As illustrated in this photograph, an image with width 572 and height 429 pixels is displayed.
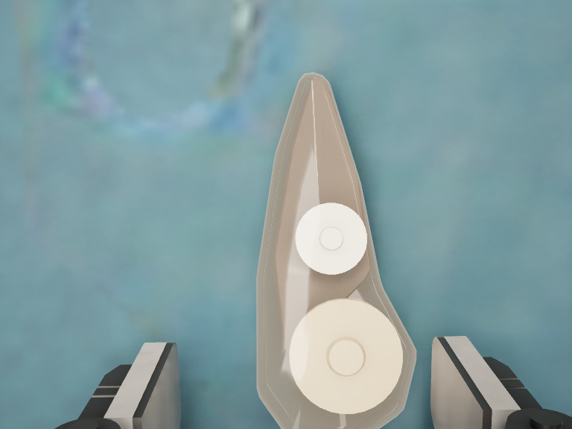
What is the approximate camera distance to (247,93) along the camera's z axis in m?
0.178

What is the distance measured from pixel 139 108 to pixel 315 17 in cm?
5.3

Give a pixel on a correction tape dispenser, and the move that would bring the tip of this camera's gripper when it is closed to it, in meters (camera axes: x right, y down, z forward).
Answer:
(322, 245), offset (0.004, -0.031, 0.009)

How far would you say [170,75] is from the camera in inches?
7.02

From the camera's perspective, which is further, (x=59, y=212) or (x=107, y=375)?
(x=59, y=212)

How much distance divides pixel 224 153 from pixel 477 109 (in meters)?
0.068

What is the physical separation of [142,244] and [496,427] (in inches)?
3.95

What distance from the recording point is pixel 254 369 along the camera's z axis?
17.4 centimetres

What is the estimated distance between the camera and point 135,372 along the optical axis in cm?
13.2

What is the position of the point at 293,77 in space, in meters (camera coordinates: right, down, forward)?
(0.002, -0.036, 0.178)

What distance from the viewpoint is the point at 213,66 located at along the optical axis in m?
0.178

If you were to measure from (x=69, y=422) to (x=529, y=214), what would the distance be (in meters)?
0.123

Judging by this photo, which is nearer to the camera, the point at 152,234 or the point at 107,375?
the point at 107,375

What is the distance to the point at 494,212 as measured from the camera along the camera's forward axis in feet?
0.573

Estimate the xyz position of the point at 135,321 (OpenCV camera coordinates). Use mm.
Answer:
(-40, 28, 175)

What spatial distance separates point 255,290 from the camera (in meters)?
0.175

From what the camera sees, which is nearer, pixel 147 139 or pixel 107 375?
pixel 107 375

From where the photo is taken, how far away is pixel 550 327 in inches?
6.81
